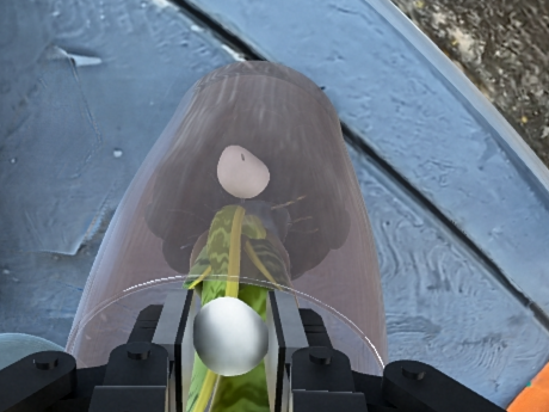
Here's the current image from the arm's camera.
<question>what depth is the surface at [8, 388] at</question>
<answer>9.2 centimetres</answer>
<question>how far away is the surface at [307, 75] from the camera in this shot</question>
<answer>31.2 centimetres</answer>
<question>How far away from the viewer does the surface at [393, 41] sit?</question>
<answer>30.0 centimetres</answer>
